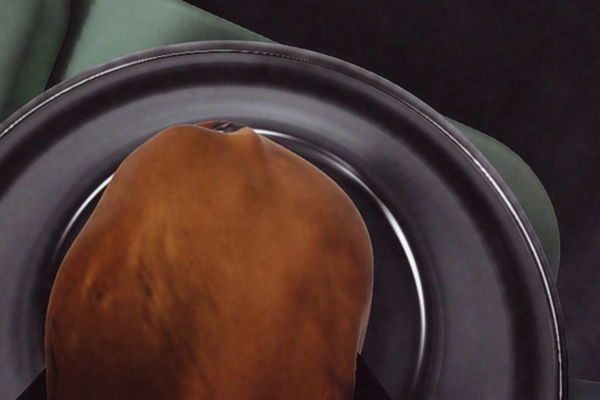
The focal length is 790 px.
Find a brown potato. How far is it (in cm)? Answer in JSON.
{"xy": [169, 322], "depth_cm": 12.0}
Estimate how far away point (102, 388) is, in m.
0.124
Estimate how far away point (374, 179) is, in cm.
26.1
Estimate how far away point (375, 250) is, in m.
0.267
